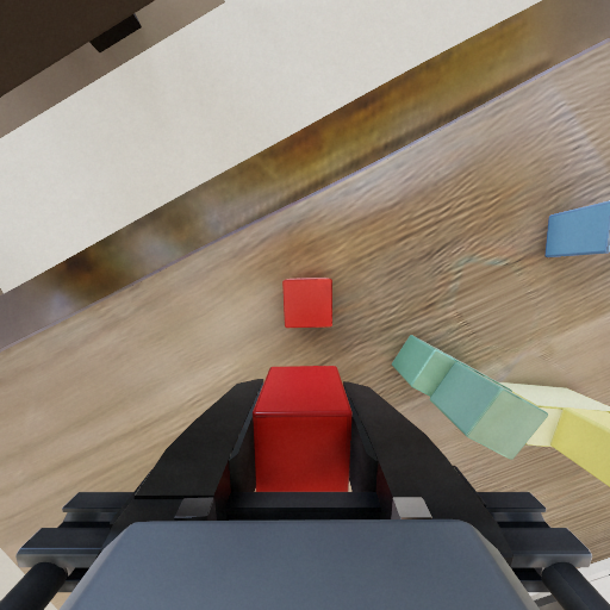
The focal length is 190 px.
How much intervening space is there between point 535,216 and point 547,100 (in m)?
0.070

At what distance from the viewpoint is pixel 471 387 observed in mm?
102

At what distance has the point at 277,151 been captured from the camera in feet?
0.402

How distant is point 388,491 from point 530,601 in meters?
0.031

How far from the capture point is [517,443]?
0.310 feet

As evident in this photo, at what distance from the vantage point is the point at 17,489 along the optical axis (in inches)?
6.60

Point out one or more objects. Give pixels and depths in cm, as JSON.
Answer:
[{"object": "red cube", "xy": [322, 414], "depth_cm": 5.5}, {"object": "blue block", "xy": [564, 234], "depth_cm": 12.6}, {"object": "long green block", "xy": [425, 365], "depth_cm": 11.9}]

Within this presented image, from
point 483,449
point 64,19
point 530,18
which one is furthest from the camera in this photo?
point 483,449

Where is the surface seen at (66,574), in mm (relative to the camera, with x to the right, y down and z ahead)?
(-43, 48, 34)

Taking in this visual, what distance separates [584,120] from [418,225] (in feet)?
0.397

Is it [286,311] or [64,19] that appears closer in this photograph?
[64,19]

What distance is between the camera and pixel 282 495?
4.2 centimetres

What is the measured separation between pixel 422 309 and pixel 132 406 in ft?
0.794

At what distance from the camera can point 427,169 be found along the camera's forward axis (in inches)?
5.08

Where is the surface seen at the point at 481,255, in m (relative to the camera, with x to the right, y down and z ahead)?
(0.127, -0.036, 0.138)

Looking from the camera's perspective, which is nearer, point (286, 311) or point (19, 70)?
point (19, 70)

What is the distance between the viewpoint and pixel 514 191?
131mm

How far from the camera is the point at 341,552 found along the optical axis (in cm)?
1.2
